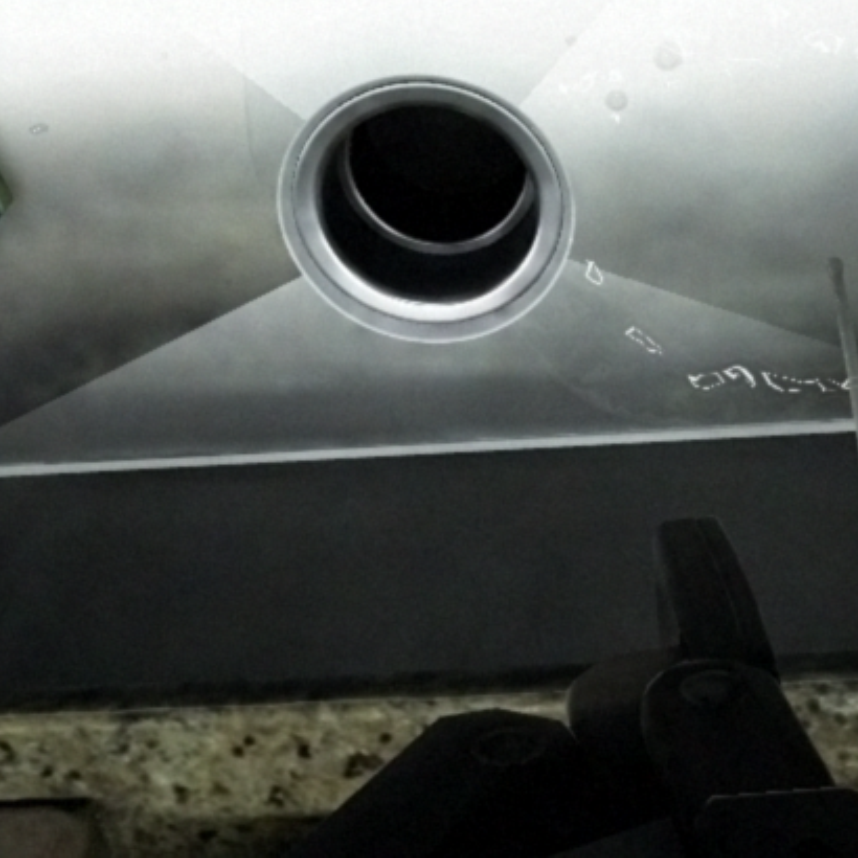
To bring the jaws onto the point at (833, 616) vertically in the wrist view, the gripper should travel 17.0cm down.
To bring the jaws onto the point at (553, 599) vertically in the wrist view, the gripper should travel 17.2cm down.
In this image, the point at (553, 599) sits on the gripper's left.
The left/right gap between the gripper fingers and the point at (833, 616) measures 8.0cm to the right.
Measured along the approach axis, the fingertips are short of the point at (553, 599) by 36.5cm.
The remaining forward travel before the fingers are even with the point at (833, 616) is 34.0cm.
